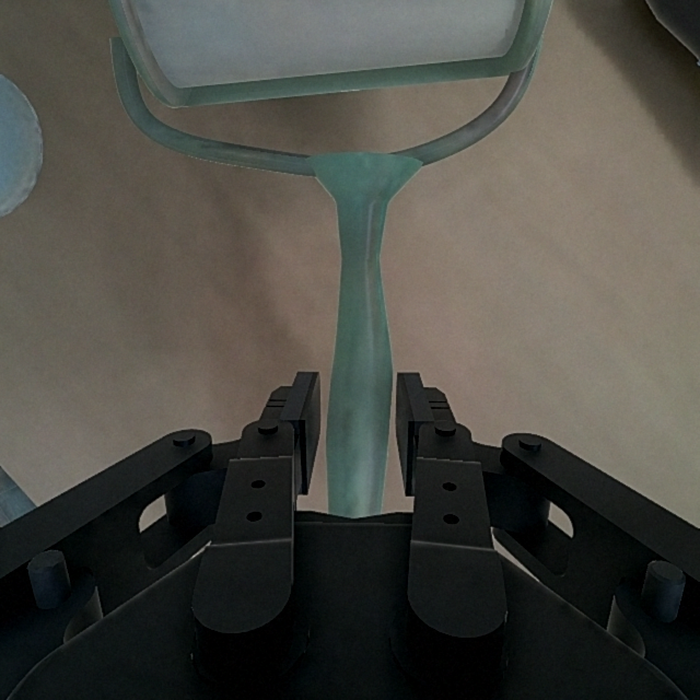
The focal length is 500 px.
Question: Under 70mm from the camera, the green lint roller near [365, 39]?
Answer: nope

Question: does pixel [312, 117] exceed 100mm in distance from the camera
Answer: yep

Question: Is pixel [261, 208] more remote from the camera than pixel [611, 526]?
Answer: yep

